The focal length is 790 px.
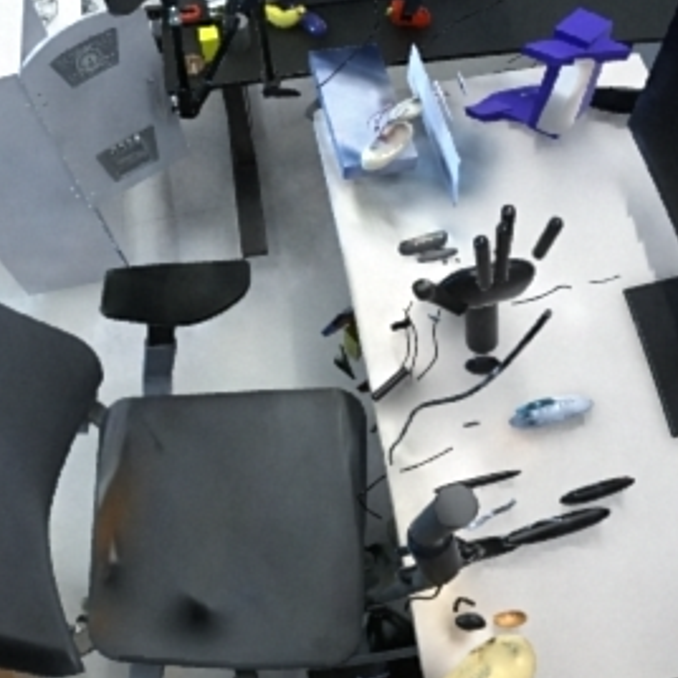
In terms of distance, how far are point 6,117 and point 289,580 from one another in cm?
96.6

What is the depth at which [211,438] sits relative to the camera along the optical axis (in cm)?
132.4

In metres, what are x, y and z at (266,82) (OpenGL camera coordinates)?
(-0.123, 0.448, -1.323)

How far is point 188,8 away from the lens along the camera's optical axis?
1370 mm

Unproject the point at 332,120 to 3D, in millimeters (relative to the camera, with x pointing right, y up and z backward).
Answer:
(-7, 320, -1127)

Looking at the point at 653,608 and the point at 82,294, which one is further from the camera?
the point at 82,294

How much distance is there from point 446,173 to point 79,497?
121.5 centimetres

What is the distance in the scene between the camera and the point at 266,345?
1926 mm

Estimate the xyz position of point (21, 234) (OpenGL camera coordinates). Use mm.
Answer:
(-729, 234, -1700)

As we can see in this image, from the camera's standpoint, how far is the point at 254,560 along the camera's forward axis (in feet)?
4.108

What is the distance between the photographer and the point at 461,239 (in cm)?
109.6

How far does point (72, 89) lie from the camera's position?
1.326m

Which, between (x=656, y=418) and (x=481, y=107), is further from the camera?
(x=481, y=107)

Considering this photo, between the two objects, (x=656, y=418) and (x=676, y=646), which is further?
(x=656, y=418)

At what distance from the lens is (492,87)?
47.04 inches

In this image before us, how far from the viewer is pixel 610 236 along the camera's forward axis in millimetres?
1096

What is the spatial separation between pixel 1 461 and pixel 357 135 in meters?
0.702

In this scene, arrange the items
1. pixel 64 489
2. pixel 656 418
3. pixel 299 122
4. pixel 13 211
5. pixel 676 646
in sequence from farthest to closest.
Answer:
pixel 299 122 → pixel 64 489 → pixel 13 211 → pixel 656 418 → pixel 676 646

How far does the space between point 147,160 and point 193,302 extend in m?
0.637

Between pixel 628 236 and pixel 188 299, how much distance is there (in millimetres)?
650

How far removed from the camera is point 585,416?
3.284 feet

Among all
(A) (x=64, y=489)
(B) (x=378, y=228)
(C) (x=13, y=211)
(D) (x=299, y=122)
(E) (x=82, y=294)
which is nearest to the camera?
(B) (x=378, y=228)

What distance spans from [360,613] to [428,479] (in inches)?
14.89
